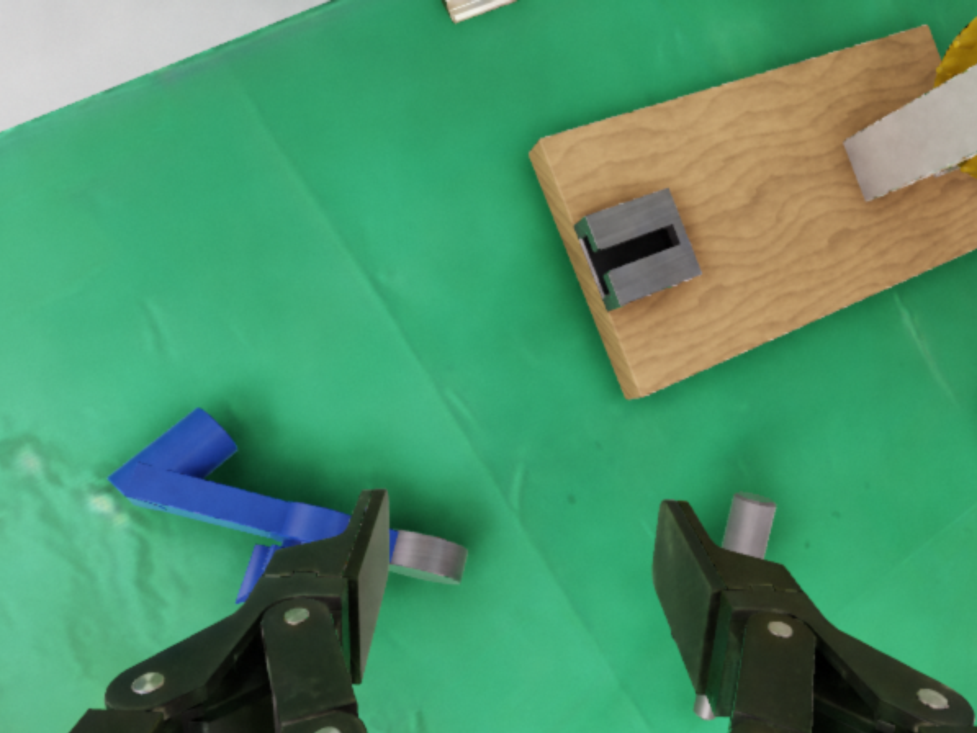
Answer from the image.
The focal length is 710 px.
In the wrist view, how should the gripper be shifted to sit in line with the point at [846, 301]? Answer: Right: 12.9 cm and up: 3.0 cm
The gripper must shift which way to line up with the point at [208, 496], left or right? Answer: Left
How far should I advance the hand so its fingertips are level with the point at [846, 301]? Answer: Roughly 12.2 cm
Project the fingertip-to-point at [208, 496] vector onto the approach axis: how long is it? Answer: Roughly 3.1 cm
